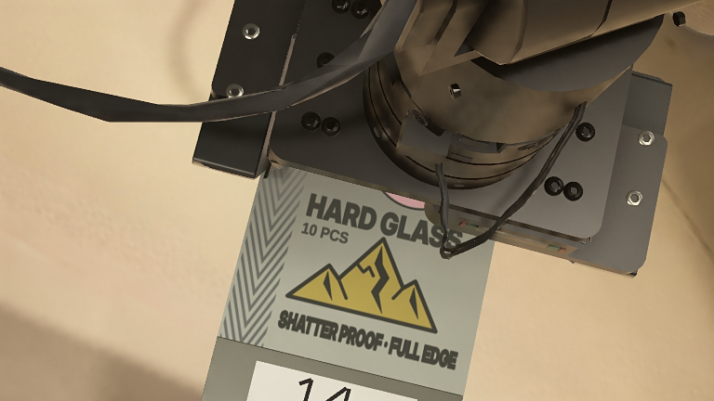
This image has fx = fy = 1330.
- Please report the distance between the lens and the point at [387, 168]. Give it in inches. Roughly is fine. Tell me briefly.
- That's 15 inches.
- So how far away from us is the point at [380, 132] in this picture in inches? Roughly is fine. Tell me briefly.
- Close to 15 inches.
- Which lies at a shorter distance from the camera: the point at [269, 197] or the point at [487, 53]? Tell me briefly.
- That's the point at [487, 53].
- Estimate the distance from the camera to the point at [493, 241]. Give it in inches. Roughly is fine. Tell me briefly.
- Looks like 20 inches.
- What's the camera's distance to the point at [423, 213] in inches? Roughly is fine. Tell me briefly.
- Around 20 inches.
- Give the 3D distance separating the point at [524, 136] and the point at [387, 168]. Give it in inches. Roughly is fine. Tell me briefly.
- Estimated: 3 inches.
- What distance is the point at [524, 136] from the camera at in inches? Roughly is fine. Tell me briefly.
- Maybe 13 inches.
